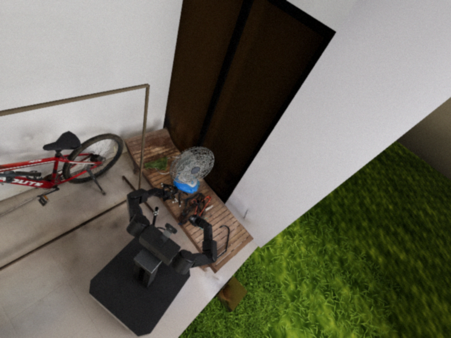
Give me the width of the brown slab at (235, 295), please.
I'd say 0.21 m.
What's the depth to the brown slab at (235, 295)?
I'd estimate 2.21 m.
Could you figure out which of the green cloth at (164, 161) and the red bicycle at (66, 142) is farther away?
The green cloth.
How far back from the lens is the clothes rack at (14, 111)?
Roughly 1.02 m.
